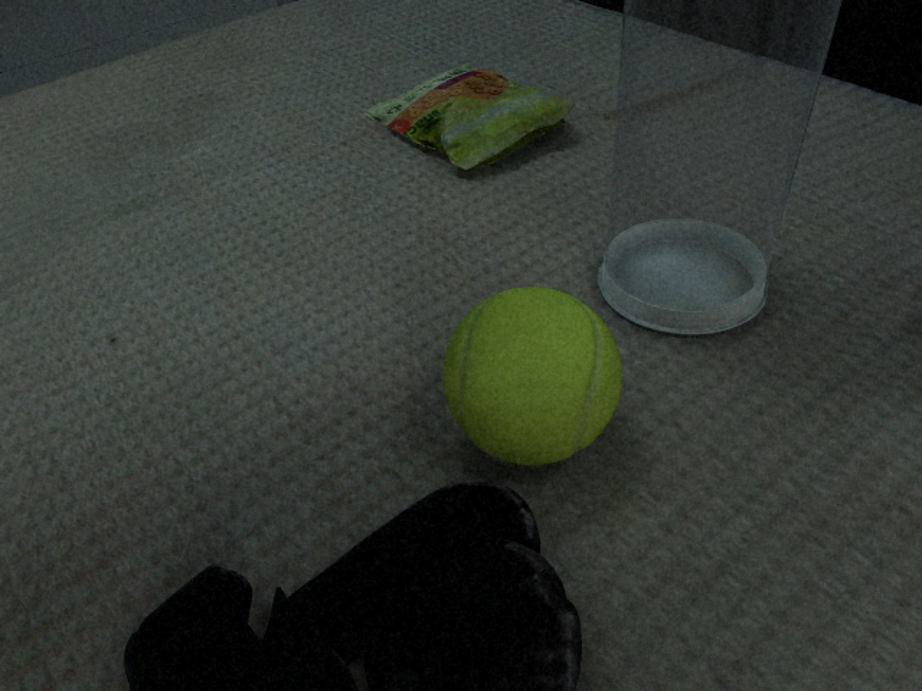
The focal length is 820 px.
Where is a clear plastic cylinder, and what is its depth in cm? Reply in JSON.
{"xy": [692, 167], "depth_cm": 30.8}
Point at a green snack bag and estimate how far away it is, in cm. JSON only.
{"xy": [496, 108], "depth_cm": 48.9}
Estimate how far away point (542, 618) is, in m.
0.229
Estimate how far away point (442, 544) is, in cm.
25.0
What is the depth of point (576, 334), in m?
0.277
